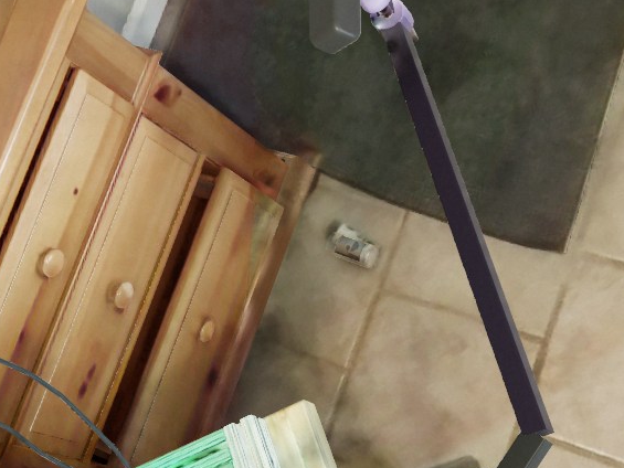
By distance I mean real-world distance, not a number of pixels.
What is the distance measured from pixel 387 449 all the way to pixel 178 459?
2.723ft

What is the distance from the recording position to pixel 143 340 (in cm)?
227.9

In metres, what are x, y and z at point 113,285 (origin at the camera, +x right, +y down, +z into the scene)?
(-0.311, 0.081, 1.930)

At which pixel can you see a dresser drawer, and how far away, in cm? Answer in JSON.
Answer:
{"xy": [144, 180], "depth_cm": 193.0}

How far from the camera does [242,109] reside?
8.197 feet

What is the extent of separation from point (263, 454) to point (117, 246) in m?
0.62

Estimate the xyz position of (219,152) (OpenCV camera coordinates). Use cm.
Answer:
(-15.7, -13.8, 210.2)

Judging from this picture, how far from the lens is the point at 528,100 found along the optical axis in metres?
2.27

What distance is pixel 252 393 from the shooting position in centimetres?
232.8

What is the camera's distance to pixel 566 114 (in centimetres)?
223.2

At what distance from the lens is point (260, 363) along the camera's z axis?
2.34 metres

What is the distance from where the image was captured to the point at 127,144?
186.9cm

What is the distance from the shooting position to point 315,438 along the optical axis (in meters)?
1.41

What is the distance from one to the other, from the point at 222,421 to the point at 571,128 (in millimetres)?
824
